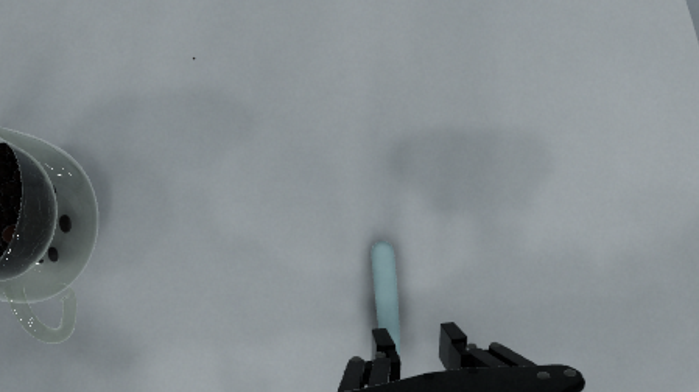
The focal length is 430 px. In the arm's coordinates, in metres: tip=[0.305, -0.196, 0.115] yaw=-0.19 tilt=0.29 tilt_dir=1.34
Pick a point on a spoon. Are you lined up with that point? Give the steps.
Spoon: at (385, 273)
Spot straight below the gripper: (396, 335)
Gap right in the image ≈ -0.007 m
Gap up in the image ≈ 0.034 m
Image right, in the arm's axes = (cos(yaw), sin(yaw)) = (cos(-0.19), sin(-0.19)) = (0.982, -0.189)
Image up, in the arm's axes = (-sin(yaw), cos(yaw)) = (0.189, 0.982)
Move = gap right × image right + gap up × image up = -0.007 × (0.982, -0.189) + 0.034 × (0.189, 0.982) = (0.000, 0.035) m
New position = tip + move = (0.305, -0.196) + (0.000, 0.035) = (0.305, -0.161) m
Distance to move = √(0.000² + 0.035²) = 0.035 m
Lined up (within 0.02 m)? 0.035 ≥ 0.02, so no
